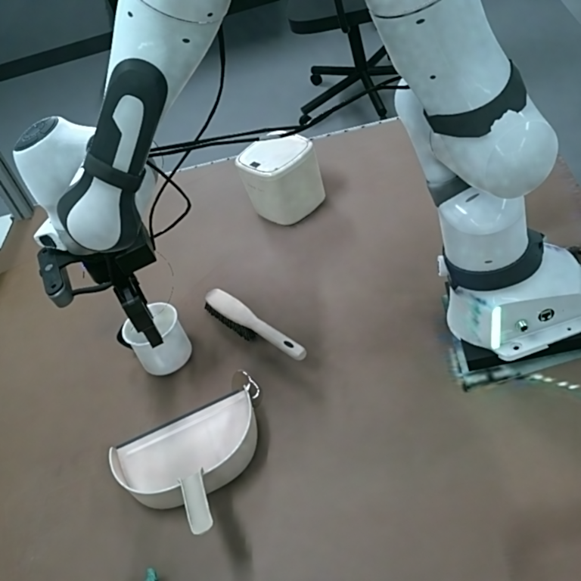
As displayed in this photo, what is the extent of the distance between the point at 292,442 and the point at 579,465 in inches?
15.20

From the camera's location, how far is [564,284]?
102.6 centimetres

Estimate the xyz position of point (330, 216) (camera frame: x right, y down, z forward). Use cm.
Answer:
(7.7, -14.3, 145.1)

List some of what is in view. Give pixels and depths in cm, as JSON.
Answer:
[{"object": "beige dustpan", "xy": [209, 444], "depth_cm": 111.8}, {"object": "white brush", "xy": [220, 306], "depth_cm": 127.6}, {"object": "white bin", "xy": [277, 175], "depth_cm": 137.5}]

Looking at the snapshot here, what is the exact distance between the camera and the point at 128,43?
30.50 inches

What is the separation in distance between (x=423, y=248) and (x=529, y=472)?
479 mm

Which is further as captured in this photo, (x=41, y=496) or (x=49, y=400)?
(x=49, y=400)

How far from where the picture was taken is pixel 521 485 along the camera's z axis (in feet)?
3.074

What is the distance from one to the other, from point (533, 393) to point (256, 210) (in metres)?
0.691

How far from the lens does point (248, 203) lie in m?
1.562

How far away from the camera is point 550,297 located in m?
1.024

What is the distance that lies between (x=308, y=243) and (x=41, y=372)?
53.9cm

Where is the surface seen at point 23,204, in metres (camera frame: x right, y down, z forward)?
(-0.619, -0.199, 1.740)

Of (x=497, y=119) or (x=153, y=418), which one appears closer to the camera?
(x=497, y=119)

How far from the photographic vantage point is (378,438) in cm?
104.6

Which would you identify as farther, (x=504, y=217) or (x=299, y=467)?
(x=299, y=467)

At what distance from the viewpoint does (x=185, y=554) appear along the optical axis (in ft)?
3.263

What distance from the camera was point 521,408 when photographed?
1.019 metres
